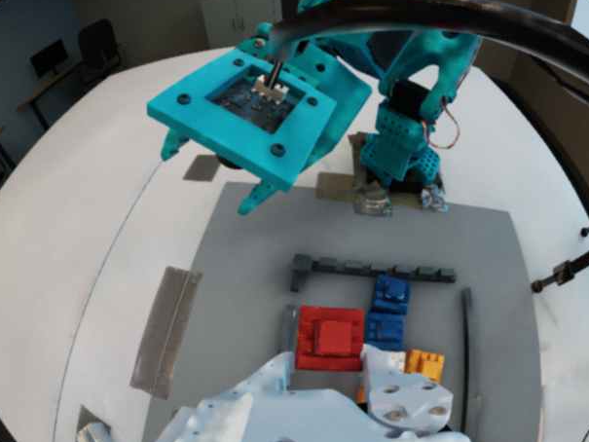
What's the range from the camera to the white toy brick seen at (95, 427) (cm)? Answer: 13.8
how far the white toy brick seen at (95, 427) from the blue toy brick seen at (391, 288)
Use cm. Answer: 32.5
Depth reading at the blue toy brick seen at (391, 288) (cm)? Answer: 19.9
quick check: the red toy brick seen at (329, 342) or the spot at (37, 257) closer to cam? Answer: red toy brick seen at (329, 342)
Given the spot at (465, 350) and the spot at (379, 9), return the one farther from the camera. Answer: spot at (465, 350)
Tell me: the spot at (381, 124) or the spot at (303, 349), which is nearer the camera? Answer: spot at (303, 349)
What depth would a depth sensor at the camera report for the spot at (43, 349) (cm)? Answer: 19.2
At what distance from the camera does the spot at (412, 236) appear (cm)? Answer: 26.4
